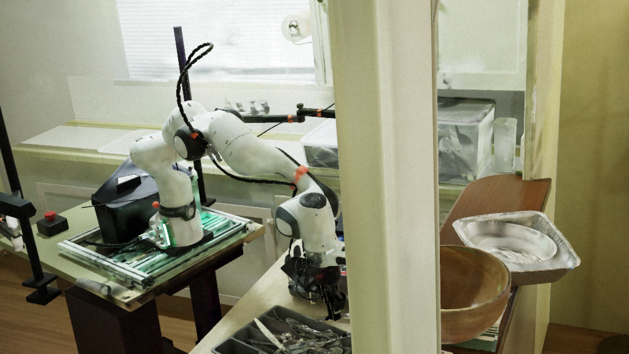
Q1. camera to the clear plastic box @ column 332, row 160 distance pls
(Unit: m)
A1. ~3.05 meters

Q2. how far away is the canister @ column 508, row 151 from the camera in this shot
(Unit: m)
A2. ~2.87 meters

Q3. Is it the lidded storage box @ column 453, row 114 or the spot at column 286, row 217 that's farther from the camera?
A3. The lidded storage box @ column 453, row 114

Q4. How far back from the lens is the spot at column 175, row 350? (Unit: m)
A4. ~3.11 meters

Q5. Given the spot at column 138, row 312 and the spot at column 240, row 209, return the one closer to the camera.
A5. The spot at column 138, row 312

